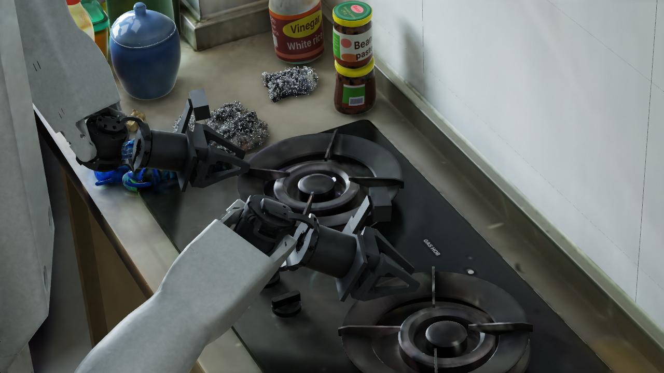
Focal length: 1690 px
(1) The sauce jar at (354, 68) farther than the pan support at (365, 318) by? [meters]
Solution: roughly 0.45 metres
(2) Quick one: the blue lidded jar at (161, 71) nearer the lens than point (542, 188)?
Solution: nope
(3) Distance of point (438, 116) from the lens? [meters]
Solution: roughly 2.70 metres
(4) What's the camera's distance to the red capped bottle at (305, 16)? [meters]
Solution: roughly 2.88 metres
